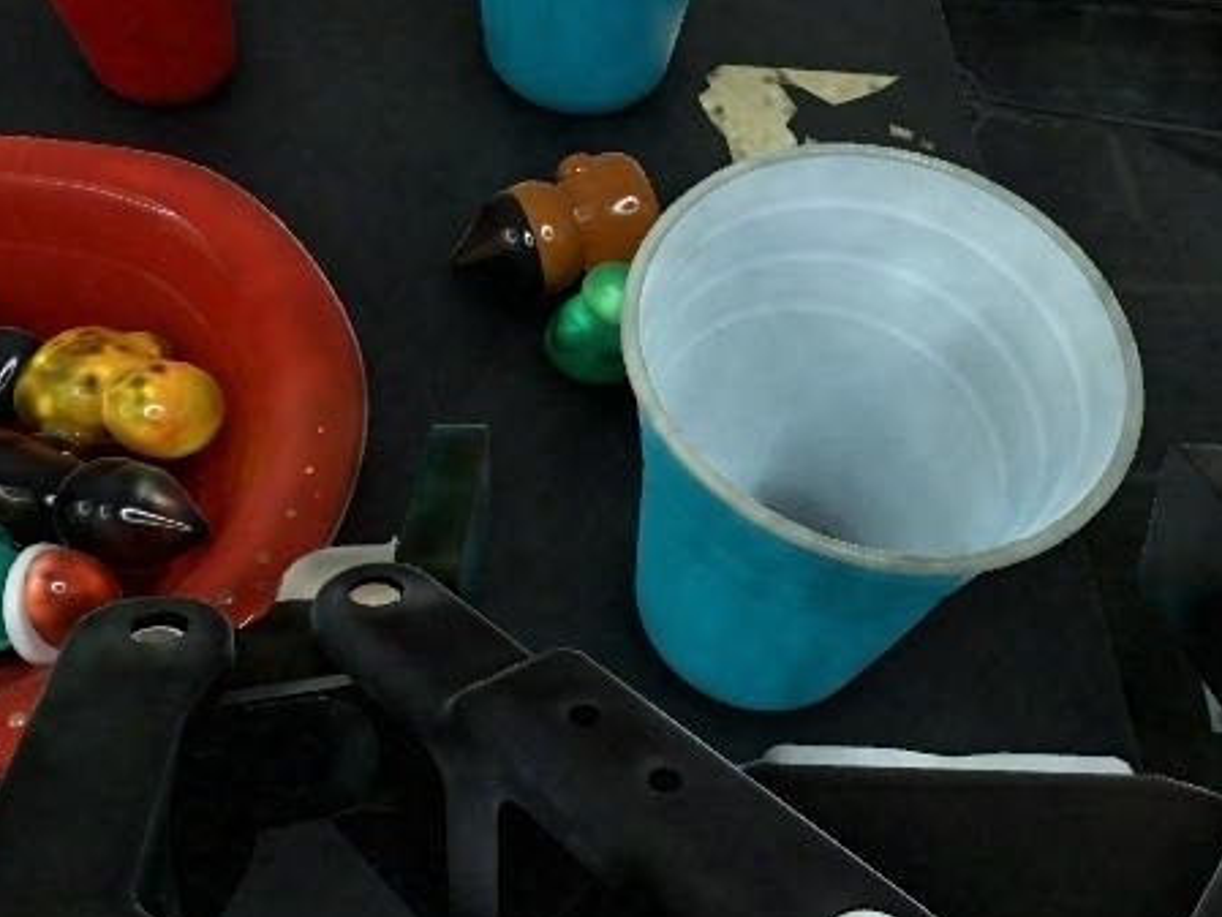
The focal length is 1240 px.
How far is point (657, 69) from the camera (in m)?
0.411
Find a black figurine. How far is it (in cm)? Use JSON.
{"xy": [121, 512], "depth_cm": 27.7}
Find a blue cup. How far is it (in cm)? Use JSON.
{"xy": [972, 385], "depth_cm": 27.4}
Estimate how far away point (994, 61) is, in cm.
155.2
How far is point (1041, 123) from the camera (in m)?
1.499
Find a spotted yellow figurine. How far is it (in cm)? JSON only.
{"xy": [170, 417], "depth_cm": 29.7}
